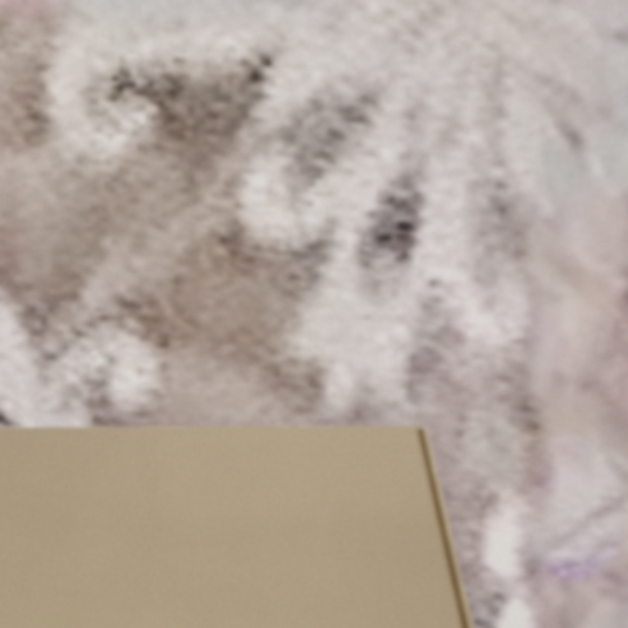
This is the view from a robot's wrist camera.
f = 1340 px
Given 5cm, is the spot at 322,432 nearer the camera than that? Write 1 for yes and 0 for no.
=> 0
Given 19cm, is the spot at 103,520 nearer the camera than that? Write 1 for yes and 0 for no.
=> 1
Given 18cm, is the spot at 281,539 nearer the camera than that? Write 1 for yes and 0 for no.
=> 1
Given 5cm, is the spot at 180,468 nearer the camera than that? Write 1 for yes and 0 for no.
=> 0
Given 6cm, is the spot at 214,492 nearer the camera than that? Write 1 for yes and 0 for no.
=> 0
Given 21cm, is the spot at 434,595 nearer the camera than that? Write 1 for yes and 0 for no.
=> 1
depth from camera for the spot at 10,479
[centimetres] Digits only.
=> 11
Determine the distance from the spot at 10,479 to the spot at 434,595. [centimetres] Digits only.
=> 4
